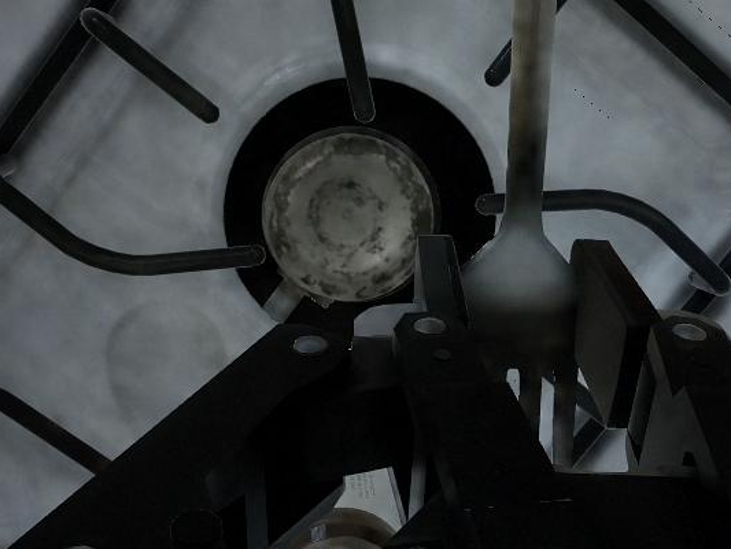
Please report the distance between the lens and the stove grate located at column 52, row 231. Use centimetres. Just the number.
Answer:
25.1
Find which of the spot at column 685, row 352 and the spot at column 532, row 530 lies farther from the camera.
Answer:
spot at column 685, row 352
The spot at column 339, row 540 — depth, in centimetres? Just the number.
Answer:
22.7
